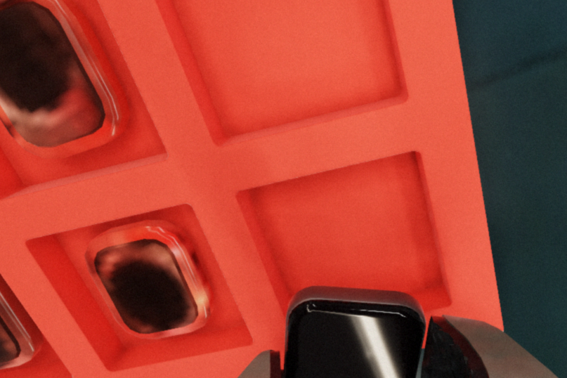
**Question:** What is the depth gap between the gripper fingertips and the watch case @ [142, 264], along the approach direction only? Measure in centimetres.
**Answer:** It's 2.2 cm.

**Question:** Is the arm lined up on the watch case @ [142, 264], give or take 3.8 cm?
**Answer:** No

